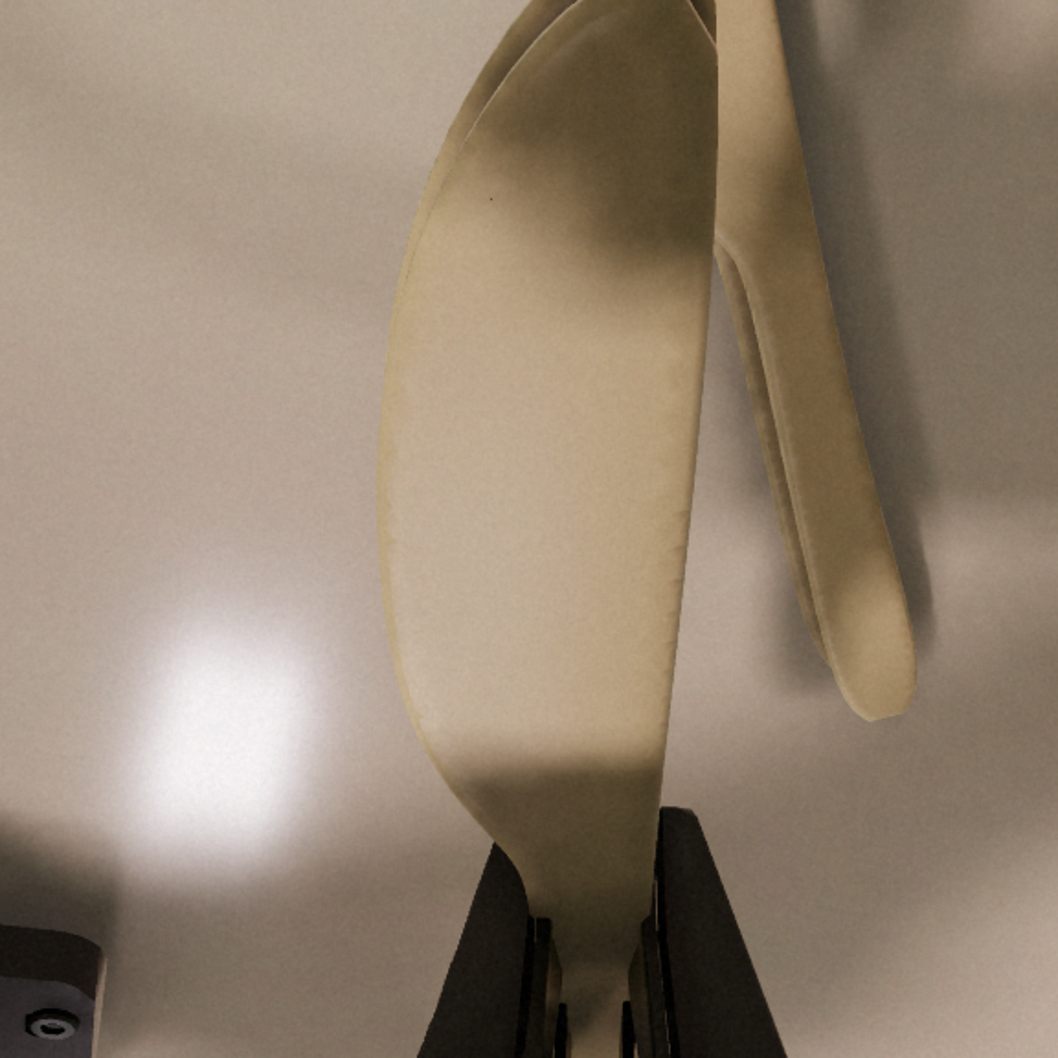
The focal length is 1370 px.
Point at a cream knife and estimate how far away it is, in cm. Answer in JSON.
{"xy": [621, 149], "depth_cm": 5.6}
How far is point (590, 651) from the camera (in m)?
0.081
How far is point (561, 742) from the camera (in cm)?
8.8
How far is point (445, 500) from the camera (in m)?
0.072
